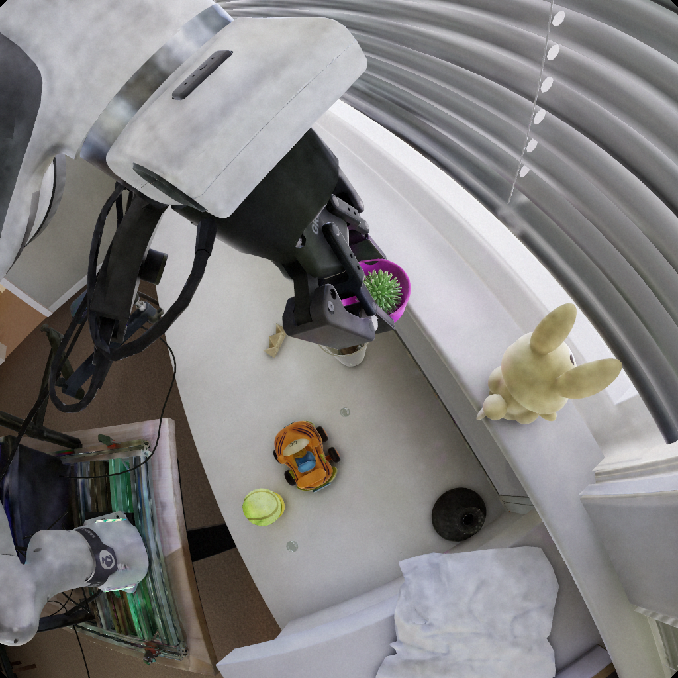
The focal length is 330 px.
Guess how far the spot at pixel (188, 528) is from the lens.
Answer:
51 inches
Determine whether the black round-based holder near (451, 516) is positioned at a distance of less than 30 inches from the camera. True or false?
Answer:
true
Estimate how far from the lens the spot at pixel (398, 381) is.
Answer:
23 inches
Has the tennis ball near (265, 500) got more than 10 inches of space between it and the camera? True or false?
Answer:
true
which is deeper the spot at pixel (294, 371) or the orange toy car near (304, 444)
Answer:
the spot at pixel (294, 371)
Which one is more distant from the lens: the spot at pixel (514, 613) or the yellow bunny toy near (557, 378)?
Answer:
the spot at pixel (514, 613)
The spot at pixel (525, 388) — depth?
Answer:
8 inches
